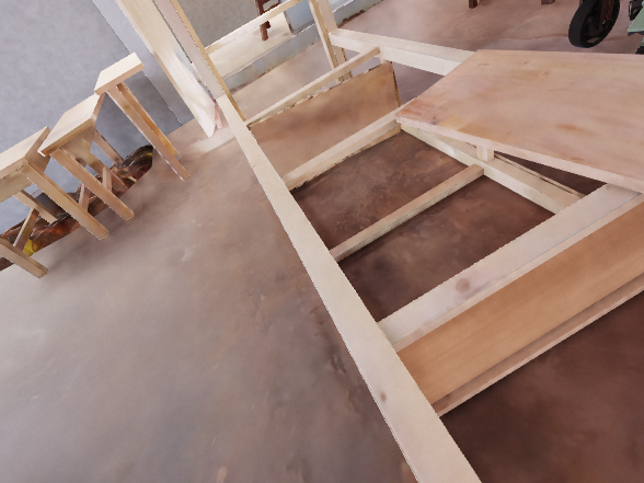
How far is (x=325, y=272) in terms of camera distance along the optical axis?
49.4 centimetres

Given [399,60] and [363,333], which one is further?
[399,60]

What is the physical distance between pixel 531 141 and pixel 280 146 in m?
0.798

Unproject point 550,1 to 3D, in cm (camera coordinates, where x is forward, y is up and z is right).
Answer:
(152.2, 107.2, 102.4)

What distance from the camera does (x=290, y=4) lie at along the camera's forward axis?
4.366ft

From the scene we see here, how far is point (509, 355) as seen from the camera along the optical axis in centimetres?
57.9

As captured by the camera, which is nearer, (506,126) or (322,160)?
(506,126)

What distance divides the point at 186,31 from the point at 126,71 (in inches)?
14.74

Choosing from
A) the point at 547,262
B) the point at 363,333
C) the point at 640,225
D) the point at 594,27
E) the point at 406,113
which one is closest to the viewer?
the point at 363,333

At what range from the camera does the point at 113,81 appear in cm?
142.6

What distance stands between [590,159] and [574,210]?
0.264 feet

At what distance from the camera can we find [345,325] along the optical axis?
0.417 metres

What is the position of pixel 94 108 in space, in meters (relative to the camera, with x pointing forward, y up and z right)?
(1.592, 0.623, -1.068)

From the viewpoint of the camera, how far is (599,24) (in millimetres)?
1074

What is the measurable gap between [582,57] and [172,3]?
4.158 ft

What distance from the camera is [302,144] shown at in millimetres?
1161

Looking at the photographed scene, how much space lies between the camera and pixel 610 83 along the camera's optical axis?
0.512 meters
